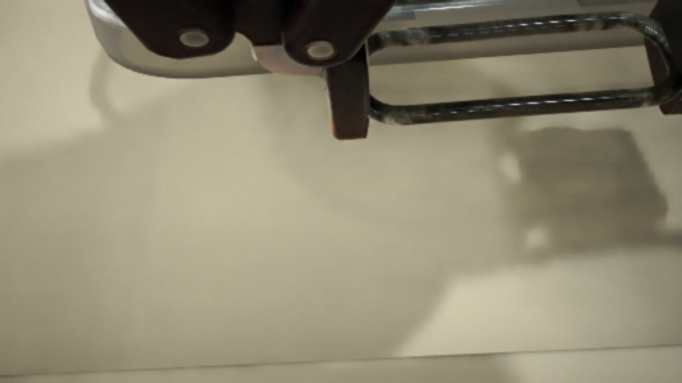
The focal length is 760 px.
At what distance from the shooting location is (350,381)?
0.080 meters

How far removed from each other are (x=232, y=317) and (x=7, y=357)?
0.167 ft

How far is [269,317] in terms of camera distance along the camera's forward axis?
0.565ft

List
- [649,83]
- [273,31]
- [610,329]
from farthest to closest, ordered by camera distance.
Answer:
[649,83] > [610,329] > [273,31]

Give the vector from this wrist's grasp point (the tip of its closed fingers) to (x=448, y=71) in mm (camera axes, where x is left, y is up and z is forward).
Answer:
(4, 14, 51)

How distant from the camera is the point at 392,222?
0.610 ft

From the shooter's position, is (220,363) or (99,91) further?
(99,91)

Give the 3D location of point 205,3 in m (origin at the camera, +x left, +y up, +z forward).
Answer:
(0.018, 0.026, 0.103)

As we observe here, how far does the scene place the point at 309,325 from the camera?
0.170 meters

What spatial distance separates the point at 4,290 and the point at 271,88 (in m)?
0.088

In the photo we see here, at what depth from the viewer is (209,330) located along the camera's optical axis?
0.171 metres

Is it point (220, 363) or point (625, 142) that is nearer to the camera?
point (220, 363)

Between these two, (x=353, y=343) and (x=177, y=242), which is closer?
(x=353, y=343)

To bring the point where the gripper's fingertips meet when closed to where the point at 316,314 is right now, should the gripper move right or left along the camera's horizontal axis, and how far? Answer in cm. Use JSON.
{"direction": "left", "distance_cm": 4.1}

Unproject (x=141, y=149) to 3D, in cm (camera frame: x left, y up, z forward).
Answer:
(5.4, 1.1, 20.7)

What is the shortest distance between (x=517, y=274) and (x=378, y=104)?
0.057 metres

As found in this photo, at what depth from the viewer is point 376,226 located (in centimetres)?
18.6

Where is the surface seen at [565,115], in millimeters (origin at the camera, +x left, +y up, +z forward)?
(-60, 21, 204)

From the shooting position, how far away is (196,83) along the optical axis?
8.74 inches

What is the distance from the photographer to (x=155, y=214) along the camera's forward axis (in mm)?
193

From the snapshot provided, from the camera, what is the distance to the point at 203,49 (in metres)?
0.113

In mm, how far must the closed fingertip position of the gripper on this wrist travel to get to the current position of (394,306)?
52

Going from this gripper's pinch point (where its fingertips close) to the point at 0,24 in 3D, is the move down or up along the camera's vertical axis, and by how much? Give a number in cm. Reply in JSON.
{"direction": "up", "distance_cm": 3.3}

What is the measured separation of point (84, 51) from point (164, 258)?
0.086m

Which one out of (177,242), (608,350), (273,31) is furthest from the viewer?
(177,242)

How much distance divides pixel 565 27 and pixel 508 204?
0.049 m
